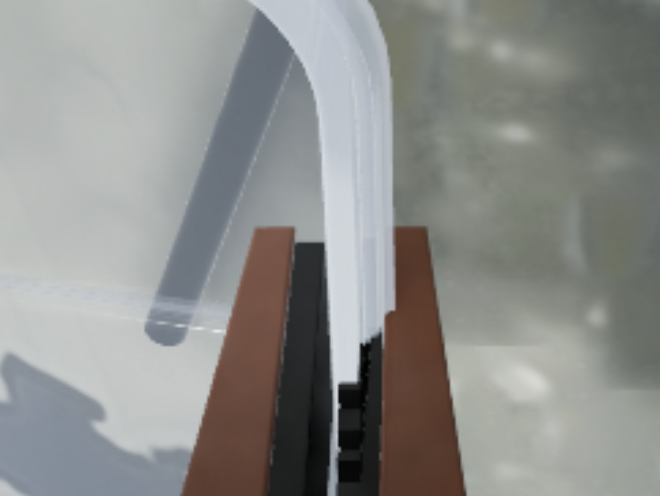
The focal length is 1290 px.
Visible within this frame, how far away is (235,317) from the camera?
0.123 metres

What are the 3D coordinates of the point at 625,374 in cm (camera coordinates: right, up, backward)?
(5.7, -2.4, -24.8)

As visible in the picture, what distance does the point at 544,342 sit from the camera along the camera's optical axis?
0.815 ft

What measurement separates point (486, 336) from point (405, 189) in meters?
0.037

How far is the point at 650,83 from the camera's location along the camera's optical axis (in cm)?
20.5

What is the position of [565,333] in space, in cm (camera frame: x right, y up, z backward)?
(4.5, -1.6, -24.6)

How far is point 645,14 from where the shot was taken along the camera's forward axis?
0.648 ft

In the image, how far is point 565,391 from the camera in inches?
10.06

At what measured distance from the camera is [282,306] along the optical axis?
4.86 inches

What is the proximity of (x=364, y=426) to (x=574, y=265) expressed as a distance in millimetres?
130

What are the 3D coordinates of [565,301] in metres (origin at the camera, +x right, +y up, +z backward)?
(0.044, -0.010, -0.240)

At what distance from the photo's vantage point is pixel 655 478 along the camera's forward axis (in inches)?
10.42

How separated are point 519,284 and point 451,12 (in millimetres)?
59

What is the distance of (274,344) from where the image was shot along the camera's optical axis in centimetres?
12.0

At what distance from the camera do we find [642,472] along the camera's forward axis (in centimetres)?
26.5
